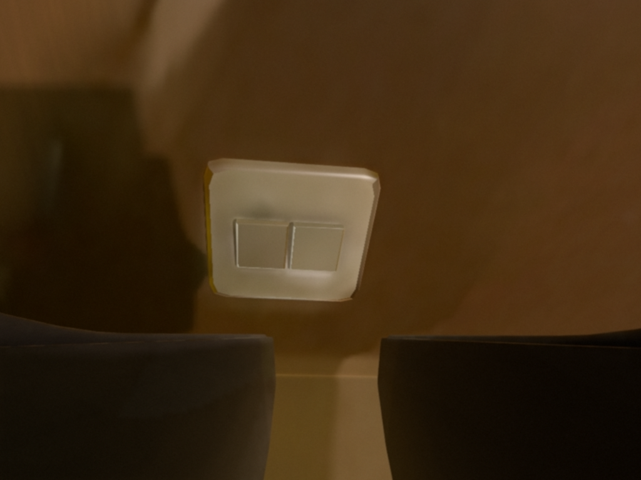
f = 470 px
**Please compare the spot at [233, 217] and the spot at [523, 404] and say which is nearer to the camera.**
spot at [523, 404]

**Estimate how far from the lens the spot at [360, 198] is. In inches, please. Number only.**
9.1

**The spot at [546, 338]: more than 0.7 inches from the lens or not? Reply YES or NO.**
YES.

